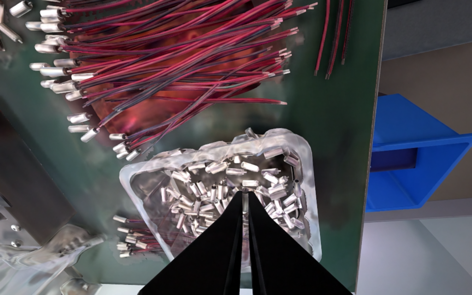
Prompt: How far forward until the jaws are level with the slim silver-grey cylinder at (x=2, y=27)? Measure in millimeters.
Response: 64 mm

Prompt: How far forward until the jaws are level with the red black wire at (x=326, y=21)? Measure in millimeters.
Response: 46 mm

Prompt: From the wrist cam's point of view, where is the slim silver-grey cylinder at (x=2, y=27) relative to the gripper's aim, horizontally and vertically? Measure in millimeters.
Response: Left 175 mm, up 95 mm

